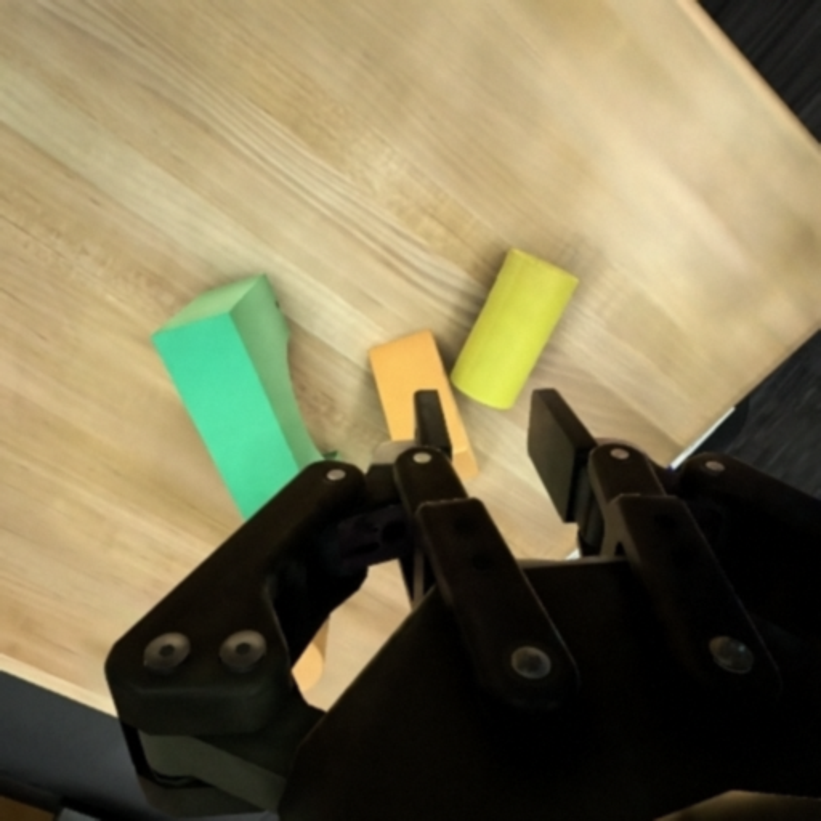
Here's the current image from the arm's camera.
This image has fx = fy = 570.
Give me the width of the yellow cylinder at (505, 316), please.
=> 3.7 cm
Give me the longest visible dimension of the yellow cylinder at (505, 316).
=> 7.8 cm
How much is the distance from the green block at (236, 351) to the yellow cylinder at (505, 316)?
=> 13.0 cm
